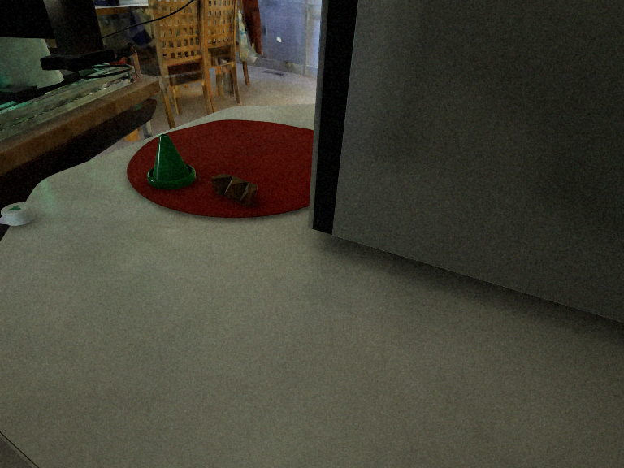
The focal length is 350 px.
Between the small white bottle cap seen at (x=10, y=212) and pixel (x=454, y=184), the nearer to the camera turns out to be pixel (x=454, y=184).
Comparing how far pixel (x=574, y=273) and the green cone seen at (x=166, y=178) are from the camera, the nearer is pixel (x=574, y=273).
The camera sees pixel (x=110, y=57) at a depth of 252 millimeters.
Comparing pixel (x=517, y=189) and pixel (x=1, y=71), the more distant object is pixel (x=1, y=71).
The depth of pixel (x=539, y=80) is 252 millimeters.
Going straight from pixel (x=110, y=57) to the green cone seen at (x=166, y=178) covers 280 millimeters.
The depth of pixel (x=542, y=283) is 333 millimeters.
